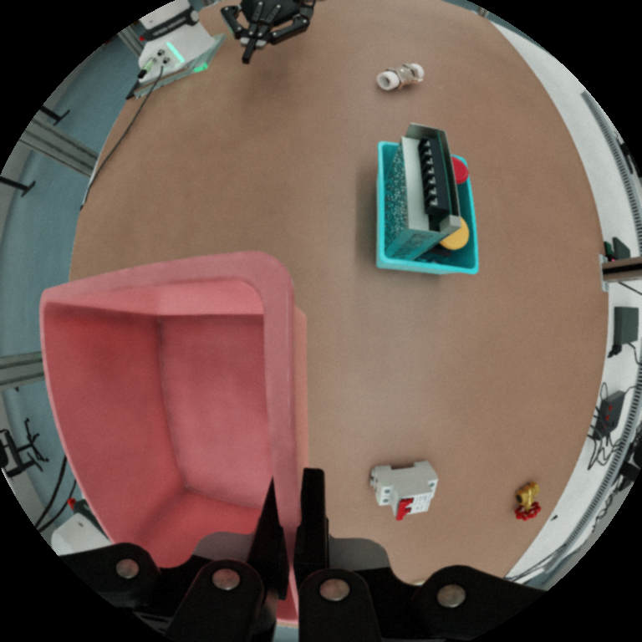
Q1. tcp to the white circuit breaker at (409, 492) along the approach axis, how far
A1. In the pointing direction, the distance still to close between the jaws and the white circuit breaker at (409, 492) is 15.9 centimeters.

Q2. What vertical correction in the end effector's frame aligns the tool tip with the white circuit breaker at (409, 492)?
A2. For the arm to point straight at the white circuit breaker at (409, 492), its up/down shift in the gripper's frame is 15.6 centimeters down.

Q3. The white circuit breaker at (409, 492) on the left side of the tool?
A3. no

